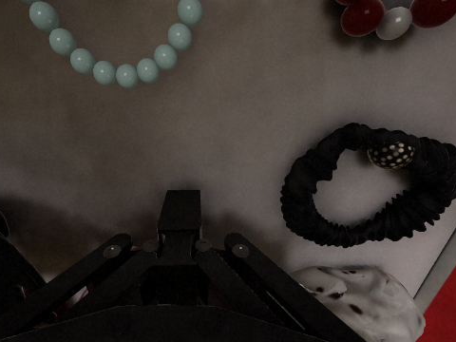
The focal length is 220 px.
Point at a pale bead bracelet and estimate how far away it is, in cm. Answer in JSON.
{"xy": [83, 58], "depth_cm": 5.9}
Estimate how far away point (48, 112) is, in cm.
7.2
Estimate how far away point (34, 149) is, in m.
0.079
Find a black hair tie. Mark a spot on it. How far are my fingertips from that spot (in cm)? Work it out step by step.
Where the fingertips would meet: pixel (184, 203), depth ≈ 9.0 cm
Black hair tie: pixel (442, 176), depth ≈ 6.6 cm
Forward = object depth - fingertip depth = 6.6 - 9.0 = -2.4 cm
Right of the fingertips ≈ 7.8 cm
Down from the fingertips ≈ -1.1 cm
Distance = √(forward² + right² + down²) = √((-2.4)² + 7.8² + (-1.1)²) = 8.2 cm
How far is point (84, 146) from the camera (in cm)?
7.8
